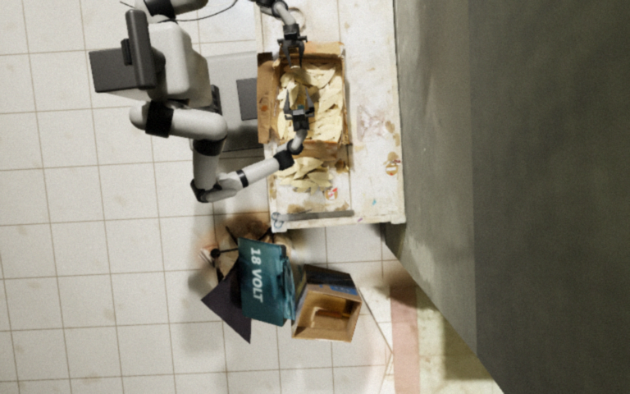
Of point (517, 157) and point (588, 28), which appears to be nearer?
point (588, 28)

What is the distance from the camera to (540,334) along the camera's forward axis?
2.489 feet

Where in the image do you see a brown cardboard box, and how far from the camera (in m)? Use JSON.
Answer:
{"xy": [333, 298], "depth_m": 2.210}

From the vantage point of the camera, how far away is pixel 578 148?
61.2cm

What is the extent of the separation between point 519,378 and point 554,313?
225 millimetres

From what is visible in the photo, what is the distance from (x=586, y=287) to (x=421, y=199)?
969mm

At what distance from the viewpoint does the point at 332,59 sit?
1.712 meters

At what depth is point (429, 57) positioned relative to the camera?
1354 mm

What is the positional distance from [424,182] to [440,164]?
8.02 inches

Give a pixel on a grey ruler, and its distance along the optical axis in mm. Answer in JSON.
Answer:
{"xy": [342, 214], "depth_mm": 1841}

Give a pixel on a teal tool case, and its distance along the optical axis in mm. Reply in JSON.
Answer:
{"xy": [269, 274], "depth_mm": 2116}

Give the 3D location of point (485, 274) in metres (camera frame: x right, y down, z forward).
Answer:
(0.389, 0.177, 1.013)

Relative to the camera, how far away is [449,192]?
124.0 cm

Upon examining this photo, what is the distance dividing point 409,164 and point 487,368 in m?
0.866

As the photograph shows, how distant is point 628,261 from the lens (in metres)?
0.524

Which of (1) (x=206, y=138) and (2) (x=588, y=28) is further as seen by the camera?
(1) (x=206, y=138)

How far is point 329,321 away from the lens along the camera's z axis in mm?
2225

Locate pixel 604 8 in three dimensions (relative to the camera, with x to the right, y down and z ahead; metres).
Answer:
(0.351, -0.229, 0.539)

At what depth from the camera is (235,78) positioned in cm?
219.5

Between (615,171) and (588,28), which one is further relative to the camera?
(588,28)
